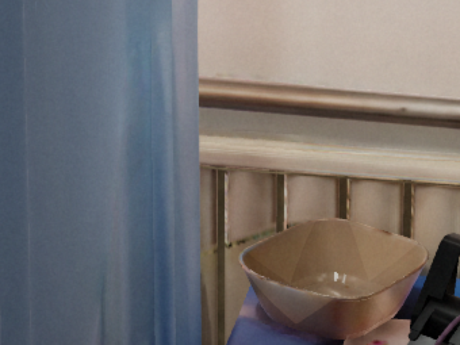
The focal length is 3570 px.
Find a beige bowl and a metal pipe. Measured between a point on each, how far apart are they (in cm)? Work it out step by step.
Beige bowl: pixel (341, 279), depth: about 455.5 cm
Metal pipe: pixel (395, 107), depth: about 452.2 cm
Gap in the image plane: about 23.1 cm
Depth gap = 455.5 - 452.2 = 3.3 cm
Total distance = sqrt(gap in the image plane^2 + depth gap^2) = sqrt(23.1^2 + 3.3^2) = 23.3 cm
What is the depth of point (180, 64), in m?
4.07
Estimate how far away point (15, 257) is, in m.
3.43
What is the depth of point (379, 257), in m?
4.53
